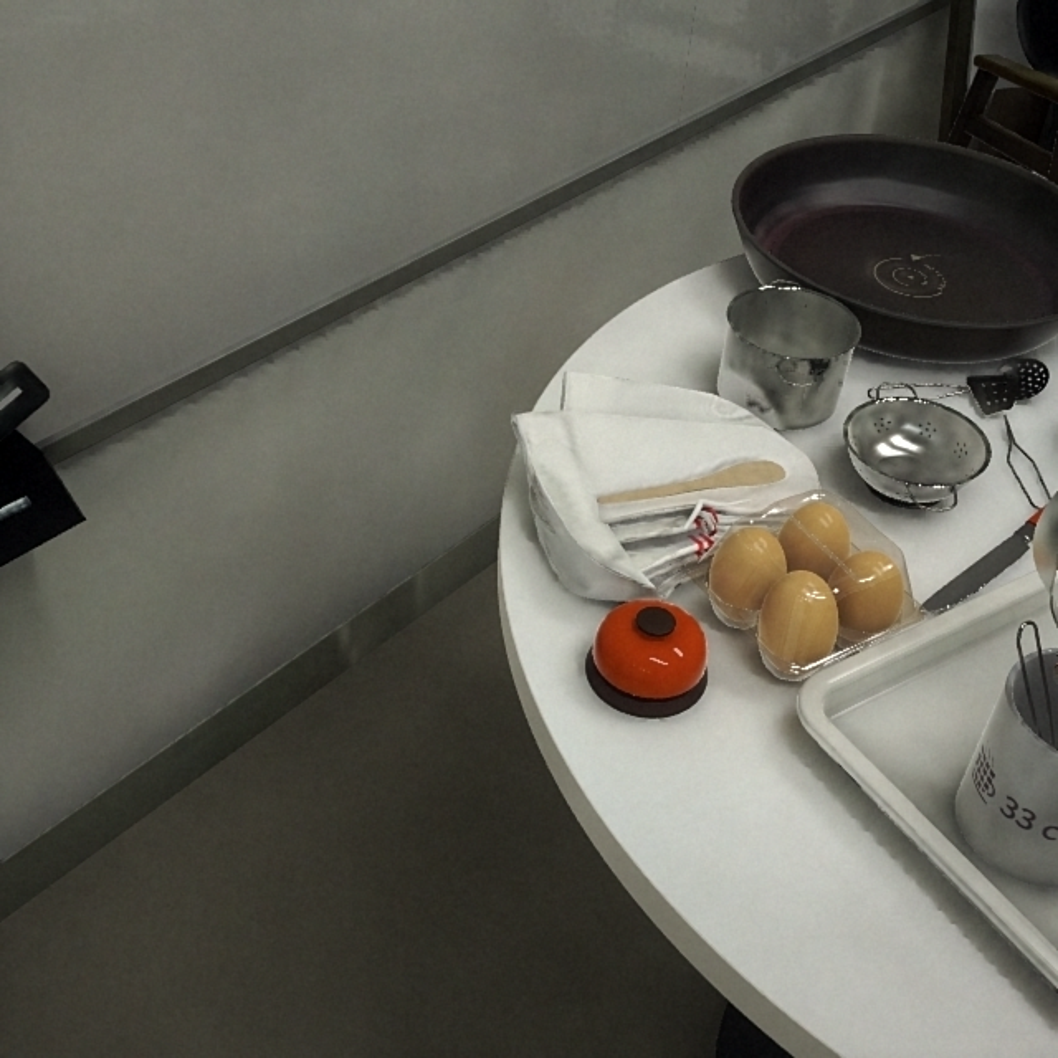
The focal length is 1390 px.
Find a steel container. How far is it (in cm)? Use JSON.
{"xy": [792, 369], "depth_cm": 96.2}
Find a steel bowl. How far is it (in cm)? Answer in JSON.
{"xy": [918, 467], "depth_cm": 96.5}
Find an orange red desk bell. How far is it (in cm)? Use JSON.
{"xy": [671, 650], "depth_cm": 77.4}
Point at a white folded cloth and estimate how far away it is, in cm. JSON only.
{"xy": [617, 539], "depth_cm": 85.2}
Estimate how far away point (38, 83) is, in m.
1.023
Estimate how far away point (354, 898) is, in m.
1.519
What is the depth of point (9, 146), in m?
1.029
